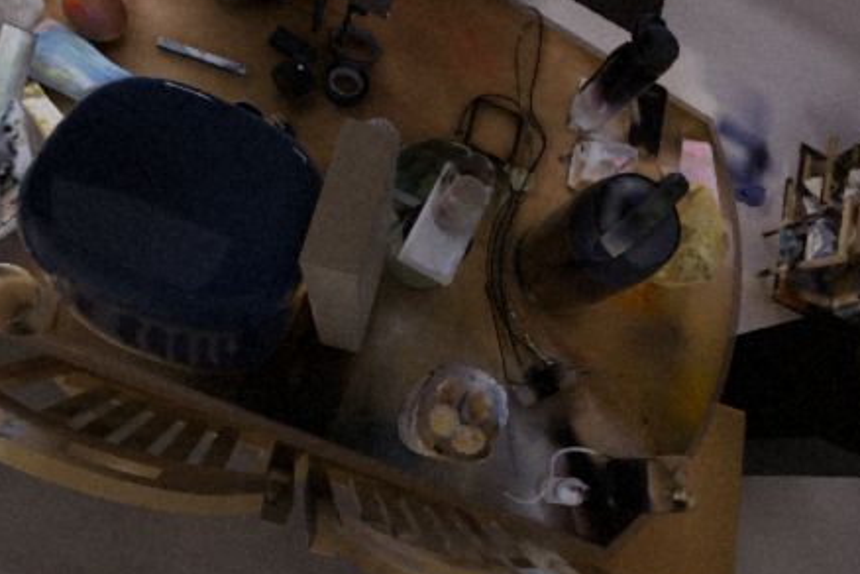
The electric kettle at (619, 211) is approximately 14.3cm in width.
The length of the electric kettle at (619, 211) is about 28.2cm.
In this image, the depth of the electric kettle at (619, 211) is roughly 81.8cm.
